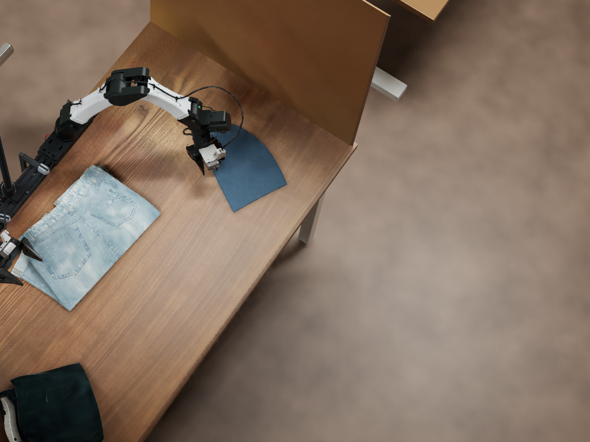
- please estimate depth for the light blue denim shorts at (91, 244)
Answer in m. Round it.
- 4.4 m.
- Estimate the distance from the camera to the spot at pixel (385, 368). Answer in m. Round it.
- 5.2 m.
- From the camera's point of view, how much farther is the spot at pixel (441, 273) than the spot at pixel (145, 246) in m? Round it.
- 0.9 m.
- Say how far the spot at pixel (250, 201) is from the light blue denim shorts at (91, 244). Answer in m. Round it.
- 0.5 m.
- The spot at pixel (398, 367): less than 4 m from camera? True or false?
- False.
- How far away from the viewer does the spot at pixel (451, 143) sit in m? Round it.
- 5.6 m.
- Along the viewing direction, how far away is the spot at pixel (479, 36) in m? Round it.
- 5.8 m.
